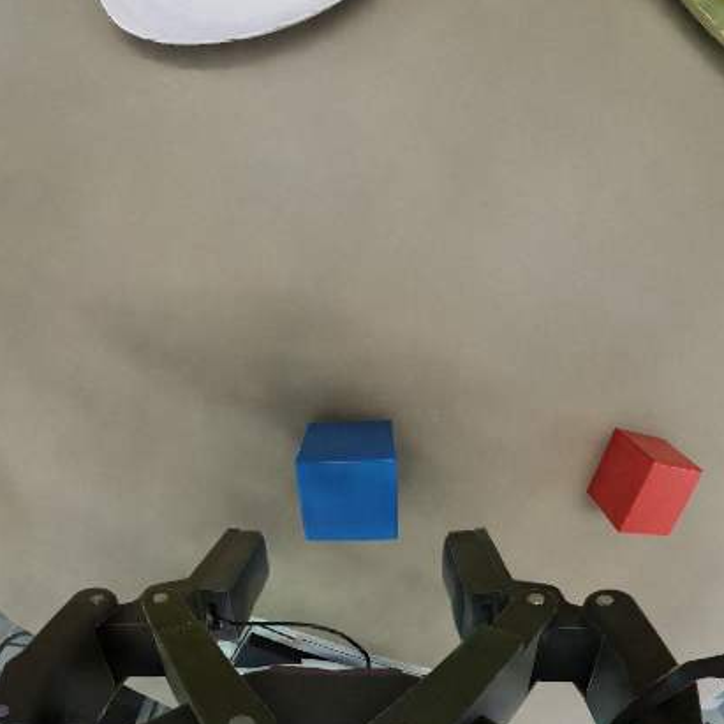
**I need to line up with the blue cube at (335, 453). How far sideways? (in millimetres)**
12 mm left.

**How much farther forward along the gripper's pointing direction is the blue cube at (335, 453) than the fingertips? (in millimetres)**
38 mm.

**Tool tip moves 20 mm along its heading. Still short of the red cube at (649, 502) afterwards?**
Yes.

